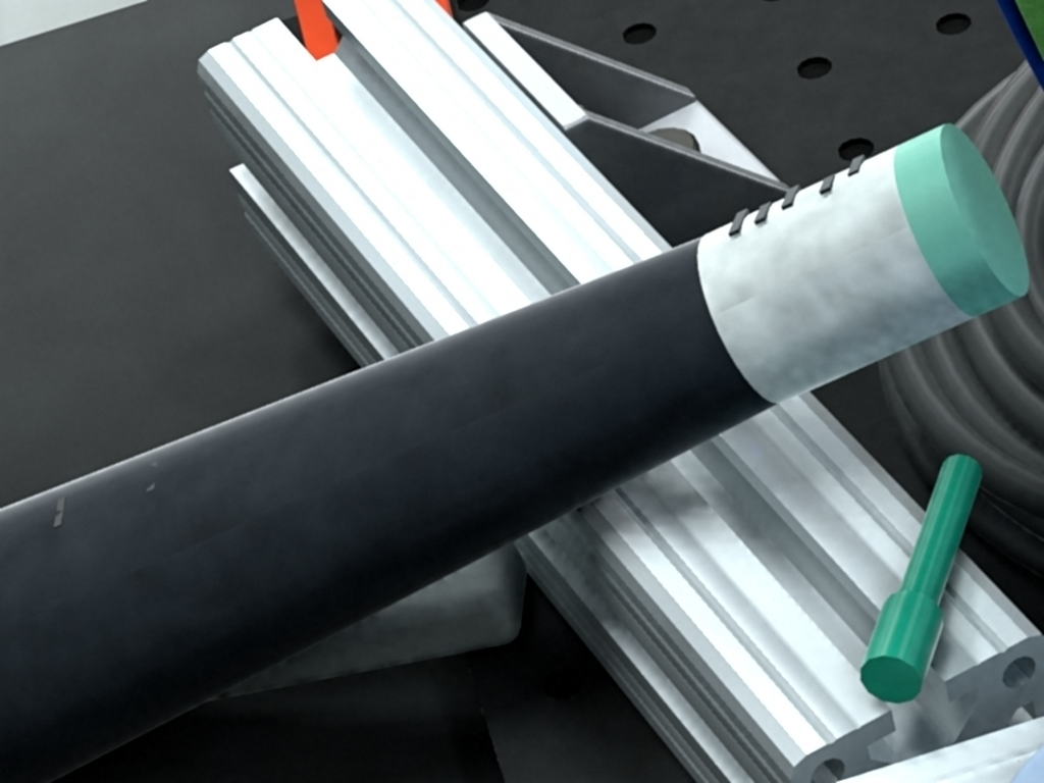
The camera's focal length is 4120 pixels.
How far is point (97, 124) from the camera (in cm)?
76.9
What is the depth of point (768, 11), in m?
0.73
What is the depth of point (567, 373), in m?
0.56
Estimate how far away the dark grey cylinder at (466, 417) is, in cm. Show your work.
Real size ≈ 3.0 cm
Endpoints: (428, 342), (525, 535)
Size in pixels = √((525 − 428)² + (535 − 342)²) = 216 px
Depth = focal length × real size / size in pixels = 4120 × 3.0 / 216 = 57.2 cm
